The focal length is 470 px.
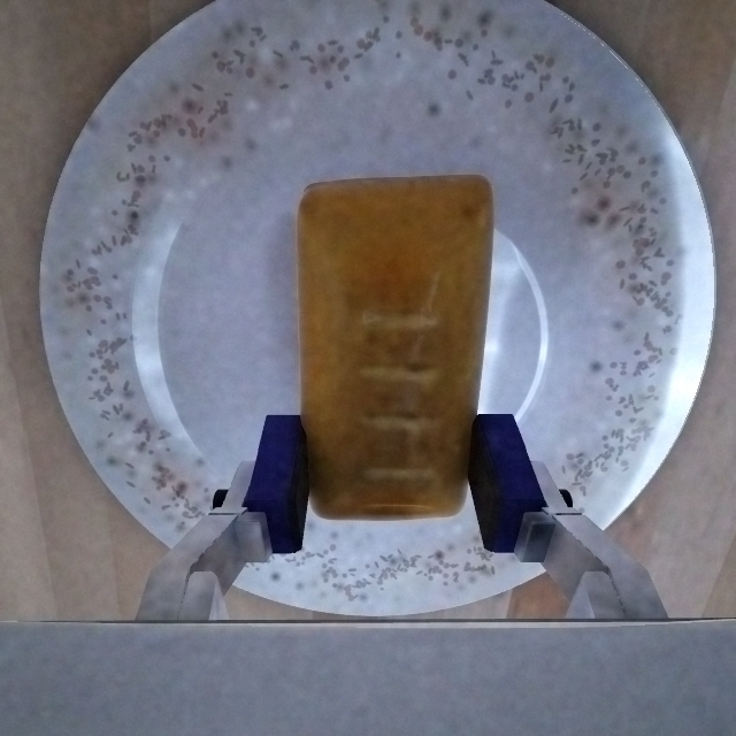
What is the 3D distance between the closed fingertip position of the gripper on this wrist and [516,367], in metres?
0.079

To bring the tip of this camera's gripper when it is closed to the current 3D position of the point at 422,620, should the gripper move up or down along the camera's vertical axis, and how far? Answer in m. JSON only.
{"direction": "down", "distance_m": 0.024}

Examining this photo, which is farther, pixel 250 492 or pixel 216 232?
pixel 216 232

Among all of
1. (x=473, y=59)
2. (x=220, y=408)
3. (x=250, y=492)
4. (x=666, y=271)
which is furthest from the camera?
(x=220, y=408)

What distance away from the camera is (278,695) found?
0.224 feet

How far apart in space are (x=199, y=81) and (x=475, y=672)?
17.7 centimetres

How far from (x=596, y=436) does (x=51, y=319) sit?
0.728 feet

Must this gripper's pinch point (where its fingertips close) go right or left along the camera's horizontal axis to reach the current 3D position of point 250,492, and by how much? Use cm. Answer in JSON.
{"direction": "left", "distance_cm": 3.5}

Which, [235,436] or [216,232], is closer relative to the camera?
[216,232]

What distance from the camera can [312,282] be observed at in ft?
0.371

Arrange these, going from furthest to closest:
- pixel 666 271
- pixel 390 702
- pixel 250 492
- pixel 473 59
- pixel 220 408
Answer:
pixel 220 408
pixel 666 271
pixel 473 59
pixel 250 492
pixel 390 702

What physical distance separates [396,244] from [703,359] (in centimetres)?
14.3

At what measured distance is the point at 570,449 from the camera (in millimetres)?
201

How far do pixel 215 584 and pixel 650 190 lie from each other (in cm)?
17.9

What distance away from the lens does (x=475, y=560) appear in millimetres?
215

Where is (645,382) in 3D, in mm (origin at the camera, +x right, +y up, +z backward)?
(111, -6, -186)

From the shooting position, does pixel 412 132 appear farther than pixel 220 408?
No

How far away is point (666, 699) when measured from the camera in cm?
6.8

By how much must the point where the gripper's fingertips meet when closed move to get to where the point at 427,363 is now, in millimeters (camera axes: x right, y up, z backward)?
(8, 21, 30)

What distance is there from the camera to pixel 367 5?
144 millimetres

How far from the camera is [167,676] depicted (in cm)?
7.1

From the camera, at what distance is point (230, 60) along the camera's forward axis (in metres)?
0.150

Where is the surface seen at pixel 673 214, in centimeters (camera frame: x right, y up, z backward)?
(10.7, 5.4, -16.3)

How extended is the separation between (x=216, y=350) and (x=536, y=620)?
0.155m

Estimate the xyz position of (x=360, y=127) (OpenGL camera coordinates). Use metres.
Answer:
(-0.003, 0.085, -0.164)

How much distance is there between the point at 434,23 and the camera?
14.6 centimetres

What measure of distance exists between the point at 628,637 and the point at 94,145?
0.643 ft
